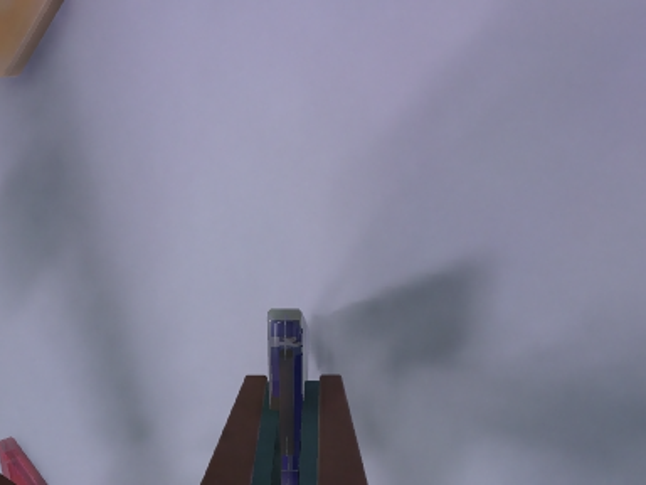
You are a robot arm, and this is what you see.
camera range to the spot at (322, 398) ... 188 mm
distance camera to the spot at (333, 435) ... 171 mm
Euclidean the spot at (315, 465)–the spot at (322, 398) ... 26 mm
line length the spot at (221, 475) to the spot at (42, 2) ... 179 mm
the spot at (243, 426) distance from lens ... 175 mm
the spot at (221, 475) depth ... 157 mm
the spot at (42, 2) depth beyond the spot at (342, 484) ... 135 mm
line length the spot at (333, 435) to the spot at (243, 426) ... 16 mm
